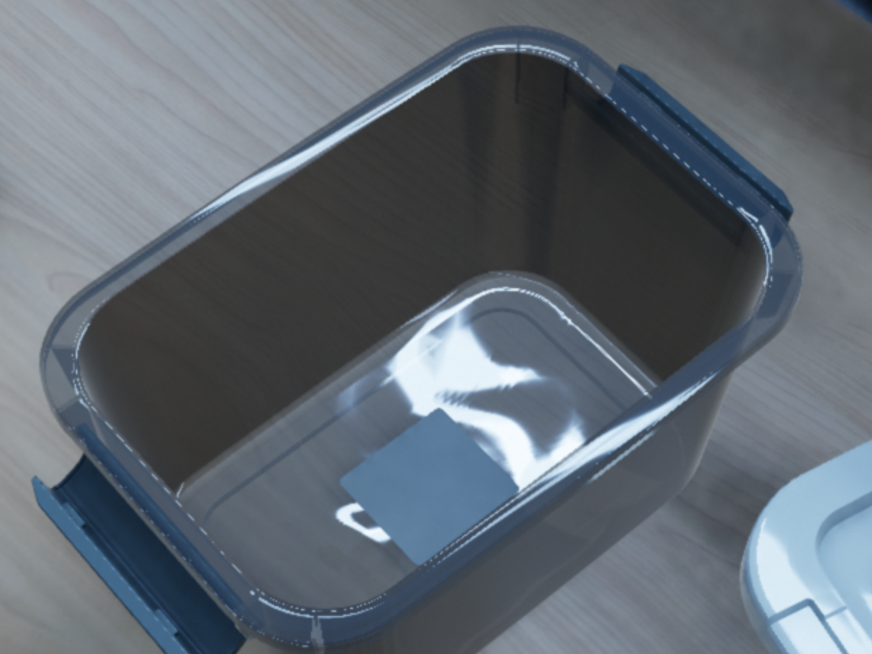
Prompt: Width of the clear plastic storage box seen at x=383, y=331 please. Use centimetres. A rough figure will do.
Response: About 19 cm, judging by the image.

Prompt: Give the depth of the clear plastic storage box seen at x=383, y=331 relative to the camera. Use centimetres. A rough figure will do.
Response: Estimated at 80 cm.

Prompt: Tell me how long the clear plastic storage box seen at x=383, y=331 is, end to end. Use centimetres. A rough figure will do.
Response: That's around 26 cm.

